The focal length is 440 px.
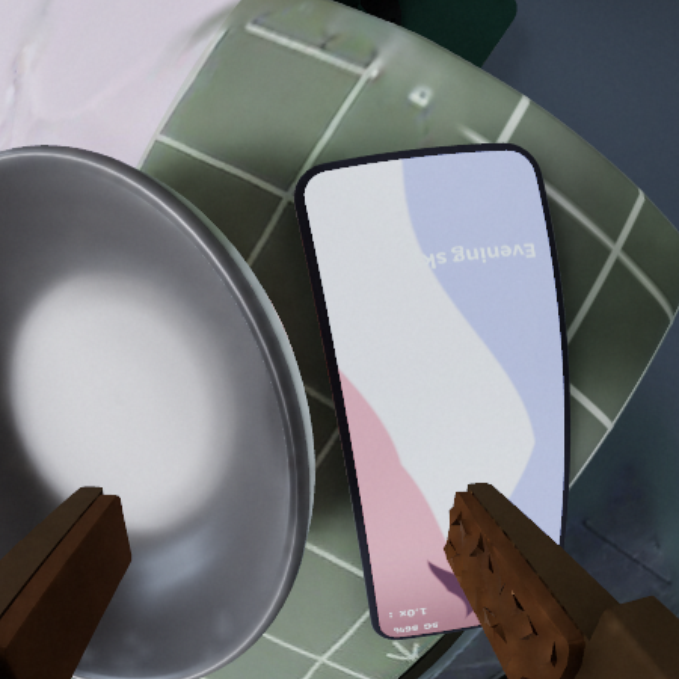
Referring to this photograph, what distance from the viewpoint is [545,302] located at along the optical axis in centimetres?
11.5

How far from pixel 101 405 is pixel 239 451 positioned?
4.6 cm

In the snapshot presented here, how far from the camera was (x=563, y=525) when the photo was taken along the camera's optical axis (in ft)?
0.400

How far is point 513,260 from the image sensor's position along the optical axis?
0.374 feet

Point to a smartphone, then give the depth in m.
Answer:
(483, 382), 0.118 m

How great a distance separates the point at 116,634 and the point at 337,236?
12.2cm

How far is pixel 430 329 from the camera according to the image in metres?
0.117

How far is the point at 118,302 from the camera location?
10.8 cm

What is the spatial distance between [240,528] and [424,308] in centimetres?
7.5

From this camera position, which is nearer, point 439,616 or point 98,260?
point 98,260

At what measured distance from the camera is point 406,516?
12.3cm

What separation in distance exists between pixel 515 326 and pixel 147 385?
0.103 metres

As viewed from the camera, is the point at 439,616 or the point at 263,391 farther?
the point at 439,616

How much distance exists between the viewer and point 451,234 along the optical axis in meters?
0.114

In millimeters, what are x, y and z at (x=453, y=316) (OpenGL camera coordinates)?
(31, 7, -116)

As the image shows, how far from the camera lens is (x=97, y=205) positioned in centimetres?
8.5

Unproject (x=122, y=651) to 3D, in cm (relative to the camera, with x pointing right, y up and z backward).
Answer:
(-5.5, -7.7, -8.1)
